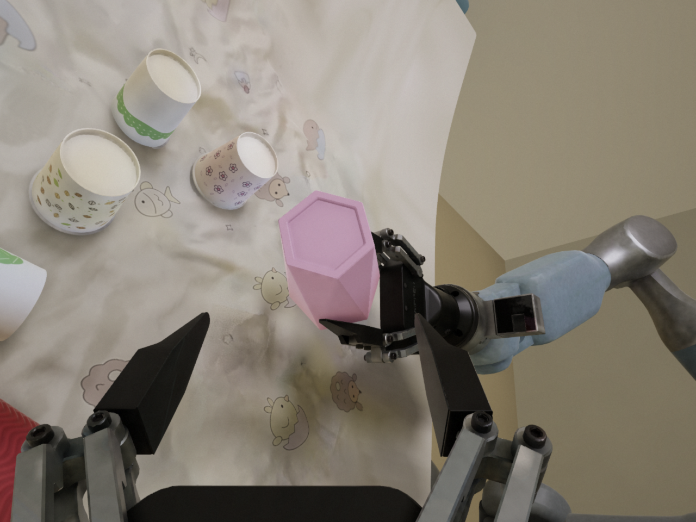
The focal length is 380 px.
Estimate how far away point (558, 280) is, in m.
0.510
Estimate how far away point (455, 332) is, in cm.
38.5
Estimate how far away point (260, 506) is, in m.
0.083
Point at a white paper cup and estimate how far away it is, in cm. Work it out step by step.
Position in the image: (163, 82)
Endpoints: (128, 137), (183, 59)
Apparent span = √((183 - 128)² + (137 - 59)²) = 95 px
Physical span ≈ 9.2 cm
Depth = focal length · physical span / apparent span = 380 · 9.2 / 95 = 36.8 cm
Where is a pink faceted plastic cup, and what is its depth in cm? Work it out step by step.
Position in the image: (327, 227)
Endpoints: (284, 266), (375, 250)
Apparent span = √((375 - 284)² + (266 - 250)²) = 92 px
Physical span ≈ 4.8 cm
Depth = focal length · physical span / apparent span = 380 · 4.8 / 92 = 19.8 cm
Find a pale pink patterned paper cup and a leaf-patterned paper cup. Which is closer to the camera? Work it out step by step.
Pale pink patterned paper cup: at (245, 155), depth ≈ 39.8 cm
Leaf-patterned paper cup: at (90, 175), depth ≈ 27.8 cm
Comparison: 27.8 < 39.8
Closer: leaf-patterned paper cup
